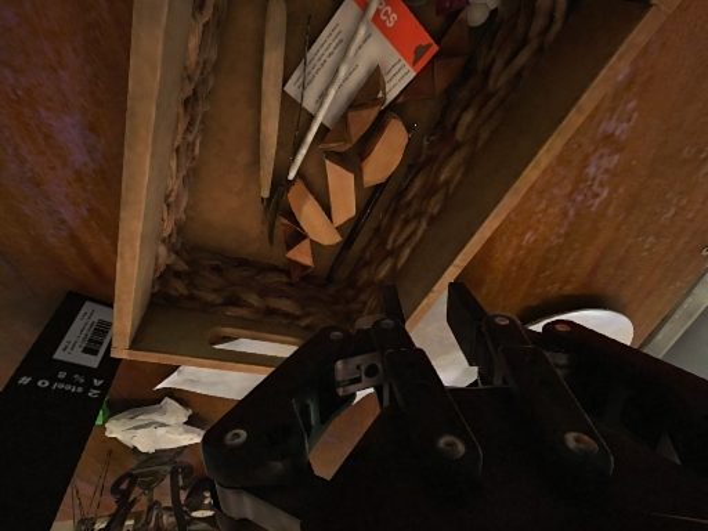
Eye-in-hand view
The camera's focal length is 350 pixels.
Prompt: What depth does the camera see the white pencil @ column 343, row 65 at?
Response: approximately 228 mm

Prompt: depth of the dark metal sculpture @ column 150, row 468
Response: approximately 514 mm

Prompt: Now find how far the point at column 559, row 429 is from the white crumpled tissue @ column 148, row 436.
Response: approximately 552 mm

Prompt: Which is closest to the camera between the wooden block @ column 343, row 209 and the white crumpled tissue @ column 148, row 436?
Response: the wooden block

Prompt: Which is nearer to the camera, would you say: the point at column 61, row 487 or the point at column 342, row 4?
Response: the point at column 342, row 4

